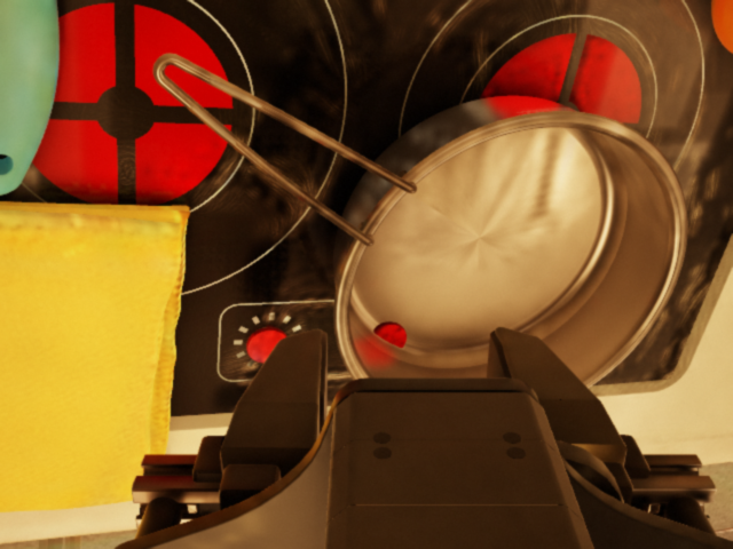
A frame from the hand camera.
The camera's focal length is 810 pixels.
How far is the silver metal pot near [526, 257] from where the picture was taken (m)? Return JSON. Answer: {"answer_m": 0.246}
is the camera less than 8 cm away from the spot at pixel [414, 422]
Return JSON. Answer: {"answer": false}
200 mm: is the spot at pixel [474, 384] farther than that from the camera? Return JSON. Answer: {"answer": false}
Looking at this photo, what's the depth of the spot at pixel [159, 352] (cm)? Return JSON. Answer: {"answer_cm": 22.4}
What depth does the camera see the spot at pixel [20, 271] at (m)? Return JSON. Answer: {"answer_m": 0.195}
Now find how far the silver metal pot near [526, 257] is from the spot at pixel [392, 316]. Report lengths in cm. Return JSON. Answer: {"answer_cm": 4.4}
